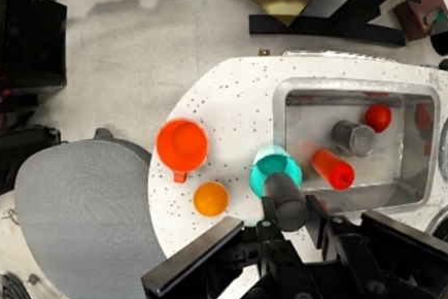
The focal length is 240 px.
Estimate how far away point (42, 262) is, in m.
0.450
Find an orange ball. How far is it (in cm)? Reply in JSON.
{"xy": [213, 194], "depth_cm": 25.9}
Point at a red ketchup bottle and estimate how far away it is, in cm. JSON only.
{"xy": [326, 165], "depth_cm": 28.8}
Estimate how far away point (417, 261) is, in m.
0.079
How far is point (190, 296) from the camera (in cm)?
7.2
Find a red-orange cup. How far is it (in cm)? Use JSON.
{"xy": [180, 134], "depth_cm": 27.5}
